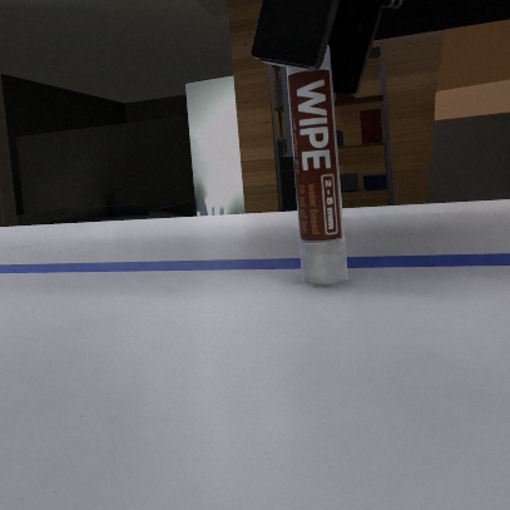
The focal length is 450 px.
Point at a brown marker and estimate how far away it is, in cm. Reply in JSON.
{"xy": [321, 187], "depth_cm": 17.1}
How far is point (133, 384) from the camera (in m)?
0.105
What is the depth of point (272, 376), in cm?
10.3
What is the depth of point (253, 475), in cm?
7.0
